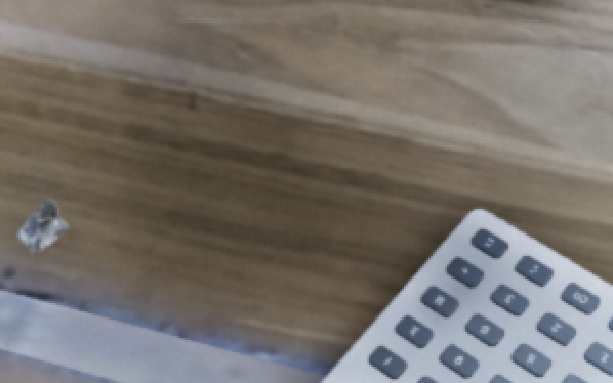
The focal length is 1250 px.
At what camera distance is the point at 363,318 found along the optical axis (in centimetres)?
28.4

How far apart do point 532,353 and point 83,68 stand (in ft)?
0.476

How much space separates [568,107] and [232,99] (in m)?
0.085

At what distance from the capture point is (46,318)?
0.959ft

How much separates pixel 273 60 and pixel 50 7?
0.220 ft

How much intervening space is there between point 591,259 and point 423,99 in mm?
62

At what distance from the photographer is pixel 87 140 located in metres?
0.322

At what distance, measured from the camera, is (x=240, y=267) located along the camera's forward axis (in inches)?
11.63

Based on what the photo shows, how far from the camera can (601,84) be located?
1.037ft

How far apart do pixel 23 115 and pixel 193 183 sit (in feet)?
0.171

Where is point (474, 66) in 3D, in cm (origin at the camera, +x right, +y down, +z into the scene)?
(4.3, -3.2, 32.3)

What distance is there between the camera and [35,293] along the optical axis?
0.297m

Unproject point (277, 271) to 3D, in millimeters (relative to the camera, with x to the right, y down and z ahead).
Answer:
(-7, 19, 294)

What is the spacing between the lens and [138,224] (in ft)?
1.002

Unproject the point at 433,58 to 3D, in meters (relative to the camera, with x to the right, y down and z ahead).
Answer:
(0.033, -0.034, 0.326)

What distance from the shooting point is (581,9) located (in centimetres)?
33.1

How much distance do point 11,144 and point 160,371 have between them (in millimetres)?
80

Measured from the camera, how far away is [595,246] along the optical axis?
289mm
